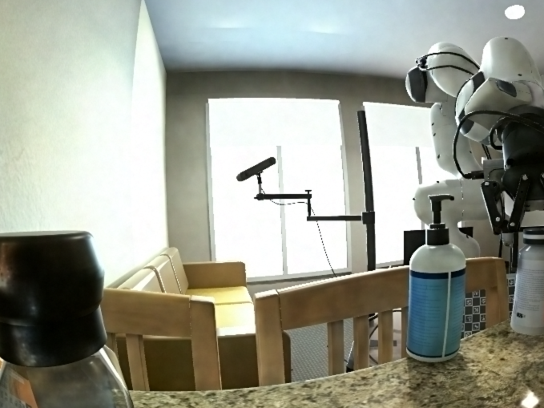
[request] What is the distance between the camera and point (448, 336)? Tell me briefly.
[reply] The depth is 283 mm.
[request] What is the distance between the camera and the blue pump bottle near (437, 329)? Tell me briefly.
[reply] The depth is 286 mm.
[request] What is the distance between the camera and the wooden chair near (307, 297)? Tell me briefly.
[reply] The depth is 419 mm.
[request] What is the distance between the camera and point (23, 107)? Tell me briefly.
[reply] The depth is 616 mm.
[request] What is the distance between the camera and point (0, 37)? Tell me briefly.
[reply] The depth is 459 mm.
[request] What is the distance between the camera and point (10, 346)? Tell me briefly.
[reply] The depth is 69 mm.
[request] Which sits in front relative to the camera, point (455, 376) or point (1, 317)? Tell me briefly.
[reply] Point (1, 317) is nearer the lens.
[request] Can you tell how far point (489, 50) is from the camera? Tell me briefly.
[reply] That's 352 mm.
